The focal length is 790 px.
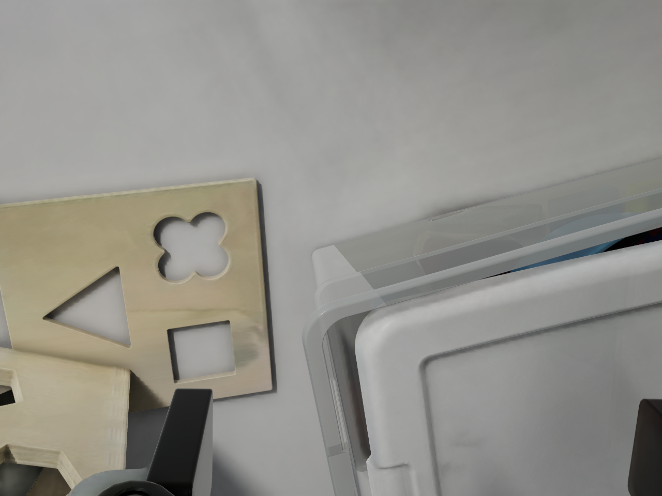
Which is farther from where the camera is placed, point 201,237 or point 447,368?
point 201,237

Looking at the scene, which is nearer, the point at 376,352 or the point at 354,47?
the point at 376,352

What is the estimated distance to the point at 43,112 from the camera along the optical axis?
0.378m

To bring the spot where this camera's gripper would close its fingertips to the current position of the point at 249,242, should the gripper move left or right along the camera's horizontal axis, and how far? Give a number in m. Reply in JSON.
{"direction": "left", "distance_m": 0.062}

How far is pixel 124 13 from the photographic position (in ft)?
1.216

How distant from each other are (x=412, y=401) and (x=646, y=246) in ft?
0.413

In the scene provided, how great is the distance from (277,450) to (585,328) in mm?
208

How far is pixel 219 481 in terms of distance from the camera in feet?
1.560

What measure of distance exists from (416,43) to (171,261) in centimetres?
17.1

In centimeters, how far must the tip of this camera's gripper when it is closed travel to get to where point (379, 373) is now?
16.7

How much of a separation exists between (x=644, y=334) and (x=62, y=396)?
278mm

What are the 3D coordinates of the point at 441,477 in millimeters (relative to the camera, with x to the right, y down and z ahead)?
(51, 106, 365)

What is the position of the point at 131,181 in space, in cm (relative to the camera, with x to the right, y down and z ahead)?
(-10.1, -3.4, 39.9)

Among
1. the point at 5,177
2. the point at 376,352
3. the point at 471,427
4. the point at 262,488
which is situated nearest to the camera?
the point at 376,352

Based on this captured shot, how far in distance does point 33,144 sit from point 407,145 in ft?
0.624

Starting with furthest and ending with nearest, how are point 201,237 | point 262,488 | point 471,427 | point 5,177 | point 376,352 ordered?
1. point 262,488
2. point 201,237
3. point 5,177
4. point 471,427
5. point 376,352

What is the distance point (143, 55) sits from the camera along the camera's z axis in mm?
379

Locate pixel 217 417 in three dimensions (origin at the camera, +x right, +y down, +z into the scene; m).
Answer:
(-0.066, 0.098, 0.459)

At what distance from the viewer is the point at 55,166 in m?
0.388

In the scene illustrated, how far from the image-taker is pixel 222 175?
409 mm

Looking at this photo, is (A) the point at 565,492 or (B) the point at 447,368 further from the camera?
(A) the point at 565,492

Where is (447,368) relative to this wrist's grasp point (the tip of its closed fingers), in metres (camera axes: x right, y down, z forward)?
(0.033, 0.018, 0.178)

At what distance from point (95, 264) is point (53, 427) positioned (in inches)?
3.37

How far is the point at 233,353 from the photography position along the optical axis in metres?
0.444

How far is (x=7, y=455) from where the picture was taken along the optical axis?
1.130ft

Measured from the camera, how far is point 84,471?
341 millimetres

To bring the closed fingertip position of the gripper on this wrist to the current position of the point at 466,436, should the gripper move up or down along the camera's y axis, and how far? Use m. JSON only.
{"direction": "down", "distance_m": 0.051}
